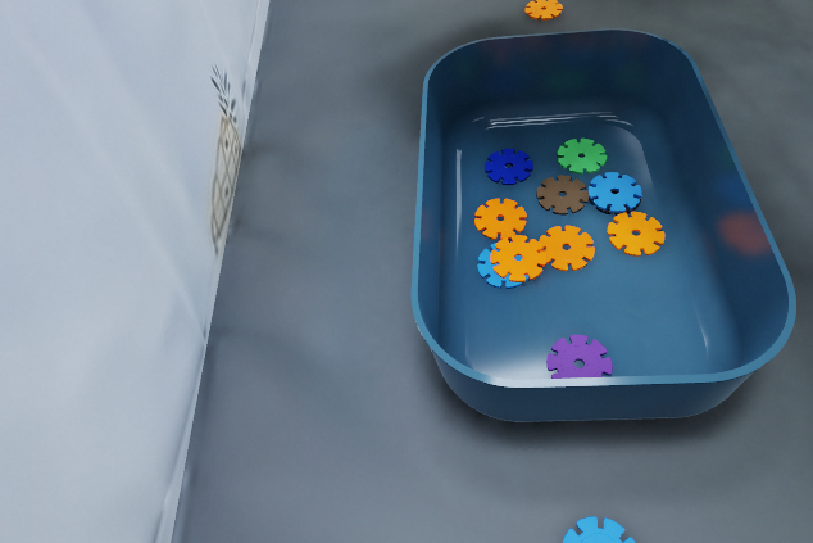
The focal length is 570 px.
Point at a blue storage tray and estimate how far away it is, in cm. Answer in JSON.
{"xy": [716, 330], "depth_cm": 29.1}
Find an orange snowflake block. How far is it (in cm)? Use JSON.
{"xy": [557, 238], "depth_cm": 33.7}
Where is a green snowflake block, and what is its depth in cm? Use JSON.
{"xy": [573, 154], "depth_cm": 37.9}
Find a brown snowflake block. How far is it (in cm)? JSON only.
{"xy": [559, 207], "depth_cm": 35.2}
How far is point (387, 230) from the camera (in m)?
0.360
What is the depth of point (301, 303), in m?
0.332
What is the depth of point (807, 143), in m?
0.372
